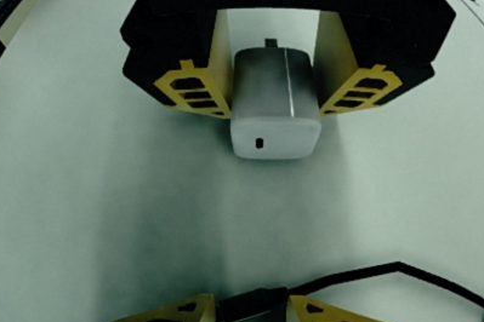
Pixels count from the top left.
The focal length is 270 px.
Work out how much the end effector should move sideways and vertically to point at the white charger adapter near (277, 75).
right 1.1 cm and up 7.4 cm
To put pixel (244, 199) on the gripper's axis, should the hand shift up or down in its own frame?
up
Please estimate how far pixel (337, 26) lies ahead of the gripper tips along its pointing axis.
3.3 cm
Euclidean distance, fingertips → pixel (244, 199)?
4.8 cm
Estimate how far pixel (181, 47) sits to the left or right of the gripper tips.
left 1.7 cm
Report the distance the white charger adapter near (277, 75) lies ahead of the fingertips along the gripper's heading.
5.0 cm
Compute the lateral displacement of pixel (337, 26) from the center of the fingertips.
right 3.1 cm
